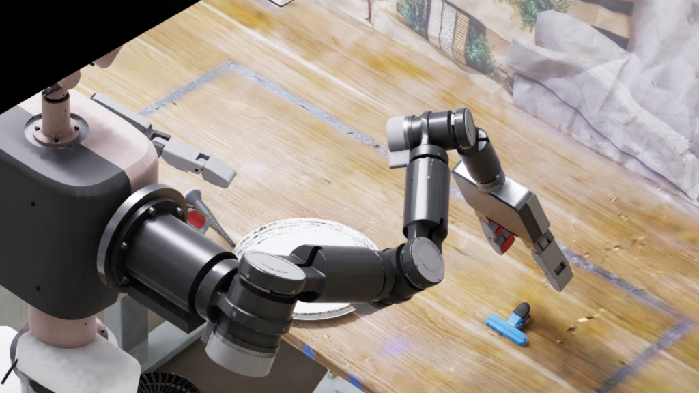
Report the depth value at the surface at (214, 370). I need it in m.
Depth: 5.34 meters.

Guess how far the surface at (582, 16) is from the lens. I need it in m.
Around 4.42 meters.

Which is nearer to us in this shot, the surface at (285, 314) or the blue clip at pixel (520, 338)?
The surface at (285, 314) is closer.

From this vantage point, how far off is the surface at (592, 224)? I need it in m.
Around 4.40 meters.

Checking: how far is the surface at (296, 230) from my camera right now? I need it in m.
Somewhere near 4.33 meters.

